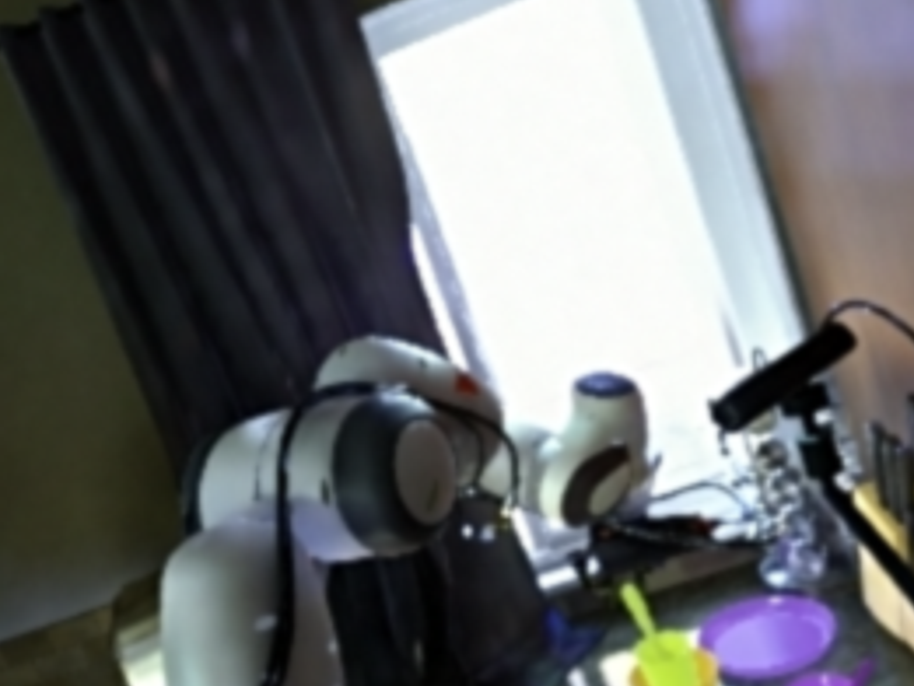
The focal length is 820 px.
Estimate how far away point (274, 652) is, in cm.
46.8
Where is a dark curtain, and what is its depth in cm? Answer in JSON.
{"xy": [281, 131], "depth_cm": 127.0}
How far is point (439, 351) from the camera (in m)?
1.297
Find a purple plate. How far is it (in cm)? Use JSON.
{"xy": [800, 624], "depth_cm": 116.8}
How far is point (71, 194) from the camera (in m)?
1.289
